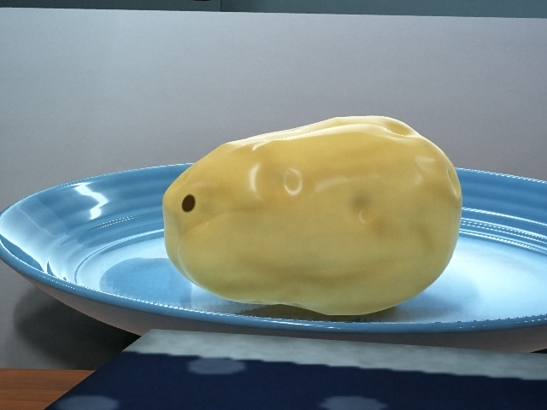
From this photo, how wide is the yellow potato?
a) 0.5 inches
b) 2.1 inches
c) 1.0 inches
b)
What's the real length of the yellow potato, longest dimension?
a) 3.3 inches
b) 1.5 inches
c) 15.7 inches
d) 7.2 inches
a)
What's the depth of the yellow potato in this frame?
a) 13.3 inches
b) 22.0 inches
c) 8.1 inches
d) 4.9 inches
b)
